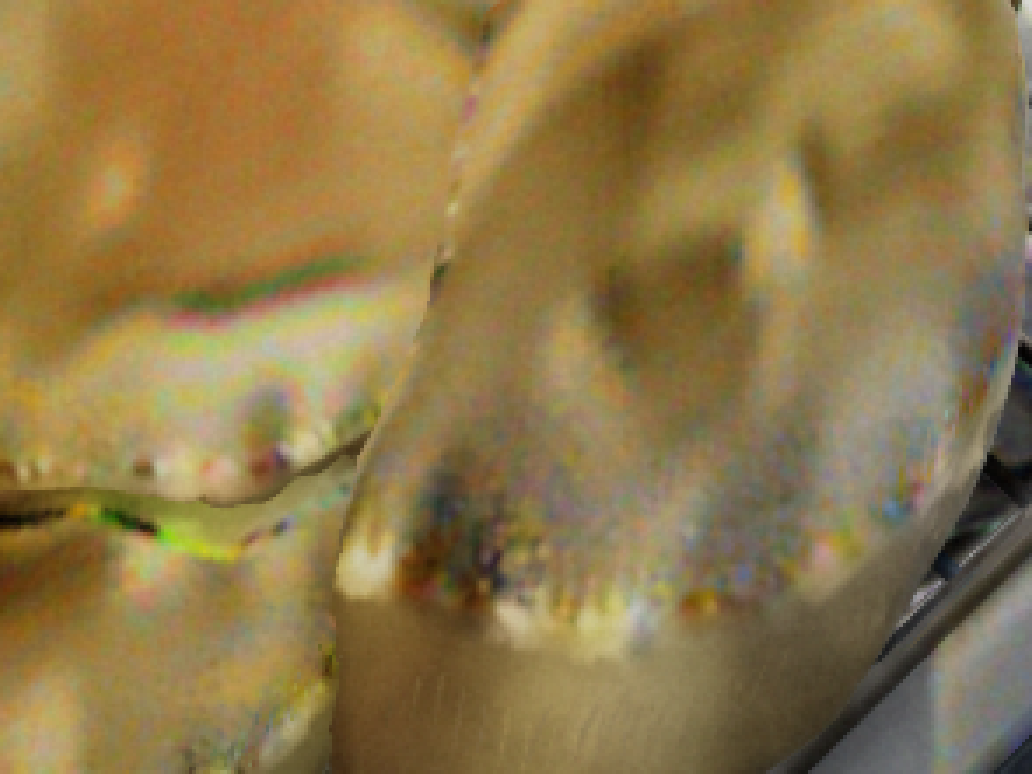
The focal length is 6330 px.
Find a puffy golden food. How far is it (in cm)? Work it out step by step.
Pixel: (732, 57)
Edge pixels: (431, 277), (993, 436)
Size in the image = √((993 - 431)² + (436 - 277)²) = 584 px
Actual size ≈ 5.4 cm
Depth = focal length · actual size / size in the image = 6330 · 5.4 / 584 = 58.5 cm
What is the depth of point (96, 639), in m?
0.570
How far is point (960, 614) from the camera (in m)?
0.605
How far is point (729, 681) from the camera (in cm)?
57.7
